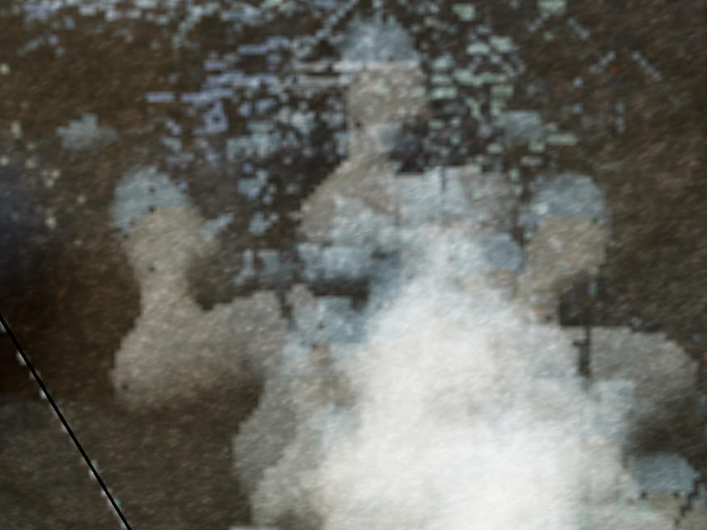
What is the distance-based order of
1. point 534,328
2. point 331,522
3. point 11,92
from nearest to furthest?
point 11,92 → point 534,328 → point 331,522

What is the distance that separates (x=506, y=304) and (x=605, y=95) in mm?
59

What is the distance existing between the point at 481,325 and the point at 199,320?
0.252 ft

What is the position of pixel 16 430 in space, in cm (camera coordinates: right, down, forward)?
(-9.8, 4.8, 19.9)

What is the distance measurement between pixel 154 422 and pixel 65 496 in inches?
1.54

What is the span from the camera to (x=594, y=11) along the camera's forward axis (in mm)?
157

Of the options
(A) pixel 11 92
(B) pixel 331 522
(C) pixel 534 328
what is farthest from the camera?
(B) pixel 331 522

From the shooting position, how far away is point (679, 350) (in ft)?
0.615

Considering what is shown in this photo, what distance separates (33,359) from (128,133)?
0.071 m

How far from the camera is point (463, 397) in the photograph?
0.635 ft

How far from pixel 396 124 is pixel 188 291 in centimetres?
7.1

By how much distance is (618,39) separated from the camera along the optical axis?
0.159m

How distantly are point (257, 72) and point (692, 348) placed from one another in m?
0.138

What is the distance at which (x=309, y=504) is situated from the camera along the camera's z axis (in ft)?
0.680

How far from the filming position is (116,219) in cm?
17.7

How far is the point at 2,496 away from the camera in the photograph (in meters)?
0.208

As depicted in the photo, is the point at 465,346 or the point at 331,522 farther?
the point at 331,522

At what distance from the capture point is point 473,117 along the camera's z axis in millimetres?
166

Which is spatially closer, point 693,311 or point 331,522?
point 693,311

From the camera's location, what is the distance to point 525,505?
20.6 centimetres

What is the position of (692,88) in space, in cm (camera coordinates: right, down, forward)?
(8.2, -4.3, 16.3)

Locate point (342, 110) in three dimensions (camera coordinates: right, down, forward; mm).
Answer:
(-3, -38, 166)

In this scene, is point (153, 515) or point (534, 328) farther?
point (153, 515)
